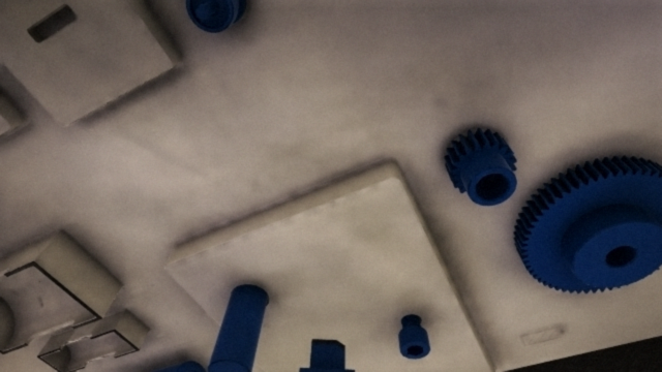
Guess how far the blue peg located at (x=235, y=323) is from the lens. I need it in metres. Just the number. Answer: 0.16
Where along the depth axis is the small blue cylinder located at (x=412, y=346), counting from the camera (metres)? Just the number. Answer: 0.17
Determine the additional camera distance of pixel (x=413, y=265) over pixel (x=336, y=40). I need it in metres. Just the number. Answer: 0.03
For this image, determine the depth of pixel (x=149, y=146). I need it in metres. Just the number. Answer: 0.15
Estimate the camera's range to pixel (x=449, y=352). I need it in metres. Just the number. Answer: 0.19
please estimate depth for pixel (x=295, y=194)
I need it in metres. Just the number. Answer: 0.16
